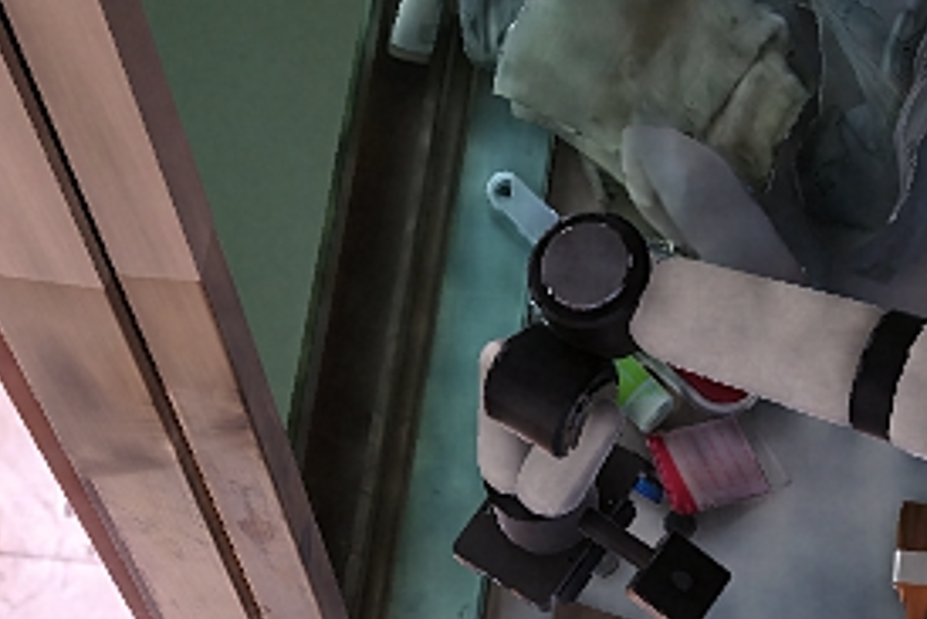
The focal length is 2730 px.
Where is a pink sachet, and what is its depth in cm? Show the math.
Location: (681, 454)
Opposite edges: (660, 477), (754, 451)
Span in the image = √((754 − 660)² + (477 − 451)²) = 98 px
True span ≈ 6.9 cm
Depth = focal length × true span / span in the image = 2730 × 6.9 / 98 = 192.2 cm
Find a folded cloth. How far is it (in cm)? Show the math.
Location: (729, 65)
Opposite edges: (522, 6), (791, 131)
Span in the image = √((791 − 522)² + (131 − 6)²) = 297 px
True span ≈ 20.5 cm
Depth = focal length × true span / span in the image = 2730 × 20.5 / 297 = 188.4 cm
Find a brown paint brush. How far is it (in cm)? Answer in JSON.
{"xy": [925, 580], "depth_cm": 177.4}
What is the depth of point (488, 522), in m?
1.51
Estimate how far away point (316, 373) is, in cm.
182.5
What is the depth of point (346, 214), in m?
1.88
